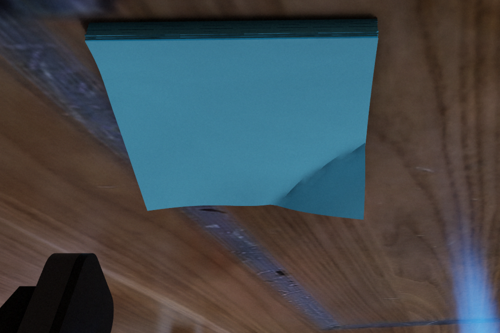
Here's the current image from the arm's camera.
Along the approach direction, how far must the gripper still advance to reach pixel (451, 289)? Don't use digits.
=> One hundred sixty-five millimetres.
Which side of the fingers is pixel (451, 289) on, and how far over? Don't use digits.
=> Right by ninety-three millimetres.
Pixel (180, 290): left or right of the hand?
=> Left.
